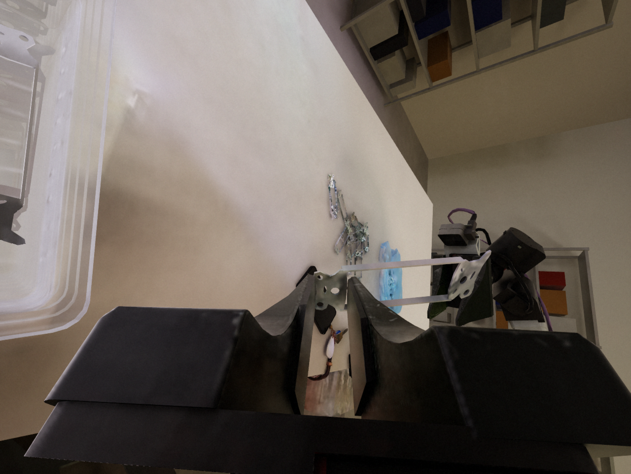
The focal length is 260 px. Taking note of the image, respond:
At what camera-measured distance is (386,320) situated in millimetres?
83

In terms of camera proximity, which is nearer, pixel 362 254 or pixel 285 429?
pixel 285 429

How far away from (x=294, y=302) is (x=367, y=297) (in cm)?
3.0

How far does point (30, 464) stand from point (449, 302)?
107.3 cm

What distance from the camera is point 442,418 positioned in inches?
1.29

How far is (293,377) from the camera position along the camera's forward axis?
78 mm

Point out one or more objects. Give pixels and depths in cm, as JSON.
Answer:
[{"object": "metal bracket", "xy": [338, 277], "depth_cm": 14.2}]

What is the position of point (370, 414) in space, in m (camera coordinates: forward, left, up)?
(0.086, -0.018, -0.059)

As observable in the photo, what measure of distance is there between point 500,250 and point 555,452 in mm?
558

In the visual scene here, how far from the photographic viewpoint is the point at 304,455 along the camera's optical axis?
25 millimetres

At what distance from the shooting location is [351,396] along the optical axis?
1.02 metres

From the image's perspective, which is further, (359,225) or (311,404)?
(311,404)

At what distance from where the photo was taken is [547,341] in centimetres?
3.2

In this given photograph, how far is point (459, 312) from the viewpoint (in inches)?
16.13

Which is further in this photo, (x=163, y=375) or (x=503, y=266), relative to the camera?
(x=503, y=266)

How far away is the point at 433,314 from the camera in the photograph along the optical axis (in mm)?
450

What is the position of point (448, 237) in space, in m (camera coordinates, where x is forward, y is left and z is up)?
(0.472, -0.243, -0.001)
